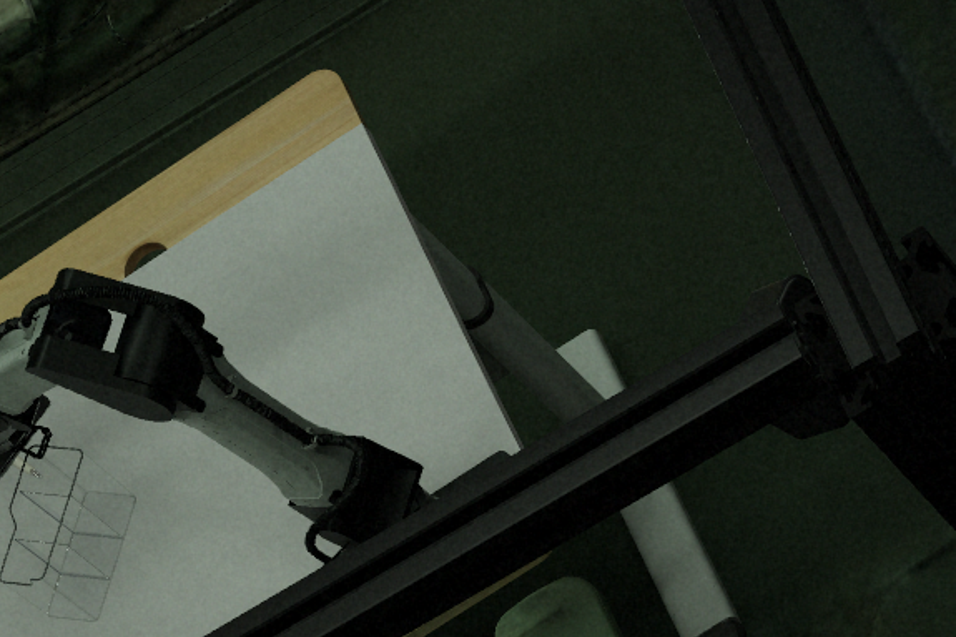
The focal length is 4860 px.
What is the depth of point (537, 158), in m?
5.208
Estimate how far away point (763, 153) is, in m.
2.544
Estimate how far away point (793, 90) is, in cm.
255.1
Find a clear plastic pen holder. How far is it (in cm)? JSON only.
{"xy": [55, 569], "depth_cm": 434.0}
